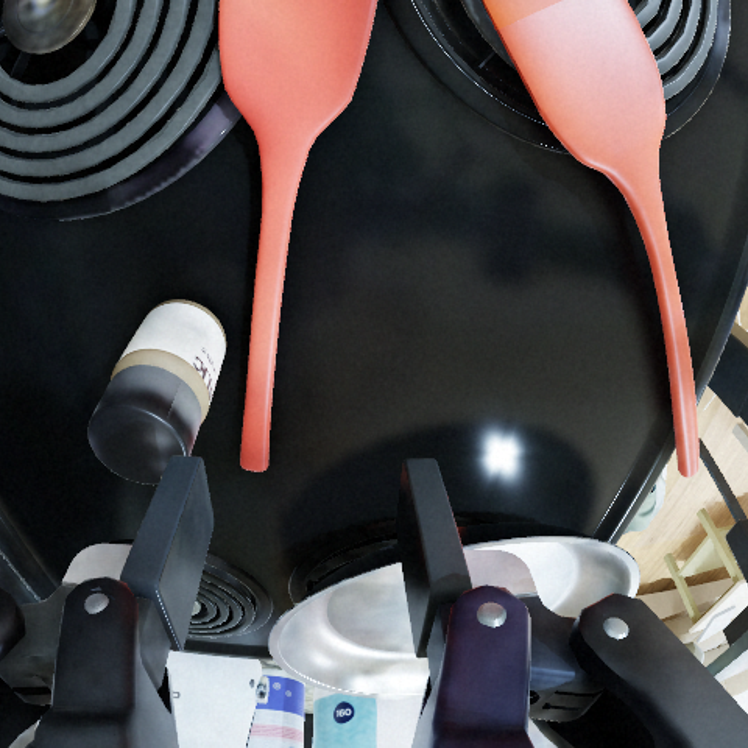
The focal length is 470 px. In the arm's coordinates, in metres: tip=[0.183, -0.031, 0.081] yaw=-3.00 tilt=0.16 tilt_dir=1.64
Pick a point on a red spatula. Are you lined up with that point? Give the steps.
Red spatula: pixel (323, 55)
Where the gripper would land: (317, 269)
Error right in the image ≈ 0.003 m
Error up in the image ≈ 0.096 m
Image right, in the arm's axes = (cos(yaw), sin(yaw)) = (cos(-3.00), sin(-3.00)) = (-0.990, -0.141)
Image up, in the arm's axes = (-sin(yaw), cos(yaw)) = (0.141, -0.990)
Move = error right × image right + error up × image up = 0.003 × (-0.990, -0.141) + 0.096 × (0.141, -0.990) = (0.011, -0.095) m
Goal = tip + move = (0.183, -0.031) + (0.011, -0.095) = (0.194, -0.126) m
Length of the move = √(0.011² + (-0.095)²) = 0.096 m
Lined up (within 0.02 m)? 0.096 ≥ 0.02, so no
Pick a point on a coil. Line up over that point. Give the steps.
Coil: pixel (50, 22)
Where the gripper would land: (317, 269)
Error right in the image ≈ -0.111 m
Error up in the image ≈ 0.127 m
Image right, in the arm's axes = (cos(yaw), sin(yaw)) = (cos(-3.00), sin(-3.00)) = (-0.990, -0.141)
Image up, in the arm's axes = (-sin(yaw), cos(yaw)) = (0.141, -0.990)
Move = error right × image right + error up × image up = -0.111 × (-0.990, -0.141) + 0.127 × (0.141, -0.990) = (0.128, -0.110) m
Goal = tip + move = (0.183, -0.031) + (0.128, -0.110) = (0.311, -0.141) m
Length of the move = √(0.128² + (-0.110)²) = 0.169 m
Lined up to begin with (within 0.02 m)? 0.169 ≥ 0.02, so no
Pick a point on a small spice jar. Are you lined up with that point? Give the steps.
Small spice jar: pixel (184, 348)
Where the gripper would land: (317, 269)
Error right in the image ≈ -0.054 m
Error up in the image ≈ -0.016 m
Image right, in the arm's axes = (cos(yaw), sin(yaw)) = (cos(-3.00), sin(-3.00)) = (-0.990, -0.141)
Image up, in the arm's axes = (-sin(yaw), cos(yaw)) = (0.141, -0.990)
Move = error right × image right + error up × image up = -0.054 × (-0.990, -0.141) + (-0.016) × (0.141, -0.990) = (0.051, 0.023) m
Goal = tip + move = (0.183, -0.031) + (0.051, 0.023) = (0.234, -0.008) m
Length of the move = √(0.051² + 0.023²) = 0.056 m
Lined up (within 0.02 m)? 0.056 ≥ 0.02, so no
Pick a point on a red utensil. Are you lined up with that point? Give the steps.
Red utensil: pixel (580, 50)
Where the gripper would land: (317, 269)
Error right in the image ≈ 0.103 m
Error up in the image ≈ 0.109 m
Image right, in the arm's axes = (cos(yaw), sin(yaw)) = (cos(-3.00), sin(-3.00)) = (-0.990, -0.141)
Image up, in the arm's axes = (-sin(yaw), cos(yaw)) = (0.141, -0.990)
Move = error right × image right + error up × image up = 0.103 × (-0.990, -0.141) + 0.109 × (0.141, -0.990) = (-0.087, -0.122) m
Goal = tip + move = (0.183, -0.031) + (-0.087, -0.122) = (0.096, -0.153) m
Length of the move = √((-0.087)² + (-0.122)²) = 0.150 m
Lined up (within 0.02 m)? 0.150 ≥ 0.02, so no
